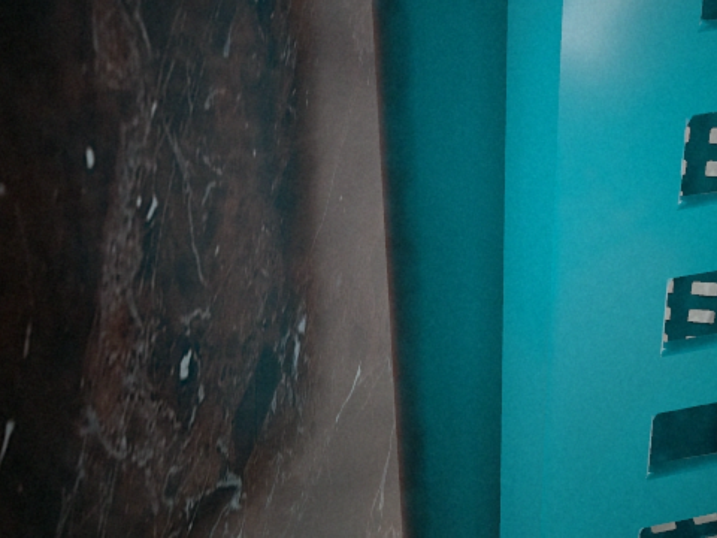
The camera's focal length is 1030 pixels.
(1) Can you estimate how far the surface at column 519, row 537 is from the surface at column 108, row 290?
Solution: 14.1 centimeters
(2) What's the z-distance of the surface at column 519, row 537 from the camera?
Solution: 7.0 centimeters
(3) Can you tell me whether the surface at column 556, row 295 or the surface at column 308, row 242 is closer to the camera?
Solution: the surface at column 556, row 295
(4) What's the camera depth reading for the surface at column 429, row 416?
Solution: 5.0 centimeters
(5) what depth is the surface at column 108, row 290 at
Solution: 19.7 centimeters
(6) Which has the larger depth value, the surface at column 684, row 124 or the surface at column 115, row 471?
Solution: the surface at column 115, row 471
(7) Estimate how far the surface at column 115, row 471 lies from the surface at column 684, row 124 in the physical scene.
Solution: 17.6 centimeters
(8) How far does the surface at column 308, row 242 sit from the surface at column 556, row 295?
Solution: 23.9 centimeters
